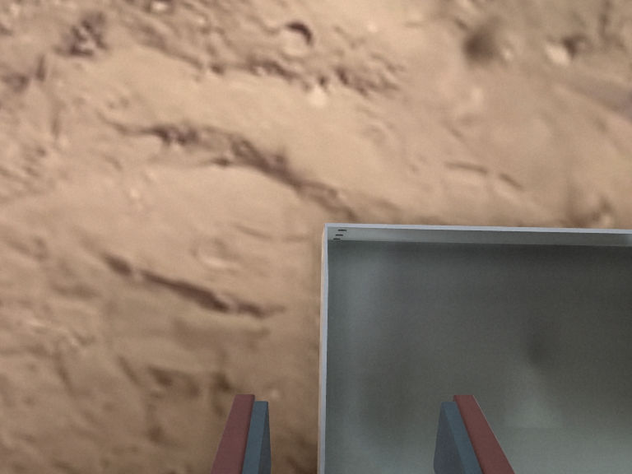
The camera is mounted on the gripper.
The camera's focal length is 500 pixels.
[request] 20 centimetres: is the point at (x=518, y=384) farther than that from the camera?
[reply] no
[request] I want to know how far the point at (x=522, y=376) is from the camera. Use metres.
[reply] 0.173
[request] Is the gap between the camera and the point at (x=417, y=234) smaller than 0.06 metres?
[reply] no
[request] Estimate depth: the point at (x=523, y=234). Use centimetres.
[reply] 13.8
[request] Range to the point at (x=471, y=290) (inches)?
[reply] 6.9
